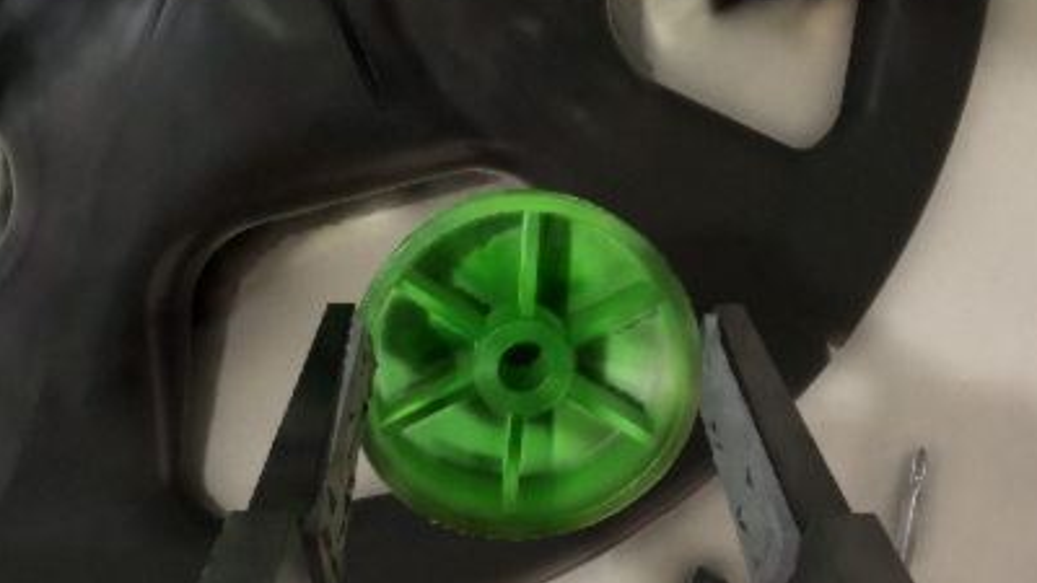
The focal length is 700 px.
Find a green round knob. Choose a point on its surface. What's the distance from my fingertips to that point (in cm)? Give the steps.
Where the fingertips would meet: at (533, 344), depth ~ 11.8 cm
Green round knob: at (512, 410), depth ~ 11.5 cm
Forward = object depth - fingertip depth = 11.5 - 11.8 = -0.3 cm
Right of the fingertips ~ -0.4 cm
Down from the fingertips ~ 1.0 cm
Total distance = sqrt(forward**2 + right**2 + down**2) = sqrt((-0.3)**2 + (-0.4)**2 + 1.0**2) = 1.1 cm
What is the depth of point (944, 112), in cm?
24.6
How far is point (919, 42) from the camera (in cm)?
24.3
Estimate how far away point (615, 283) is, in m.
0.125
